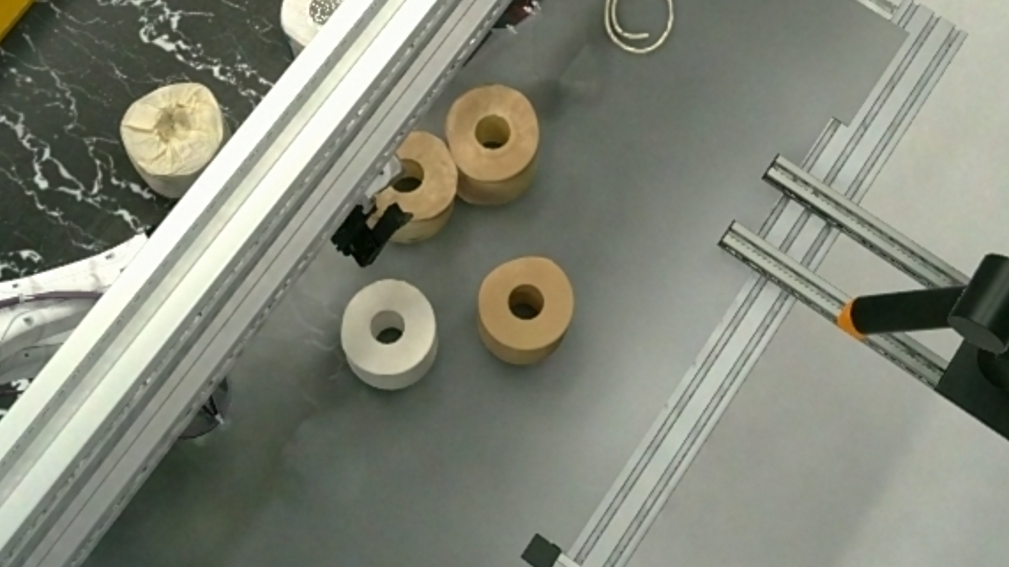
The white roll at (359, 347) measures 10cm across.
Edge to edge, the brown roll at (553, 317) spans 10cm.
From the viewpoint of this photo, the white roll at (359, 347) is 159cm away.
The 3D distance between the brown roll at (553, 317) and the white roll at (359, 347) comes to 21cm.
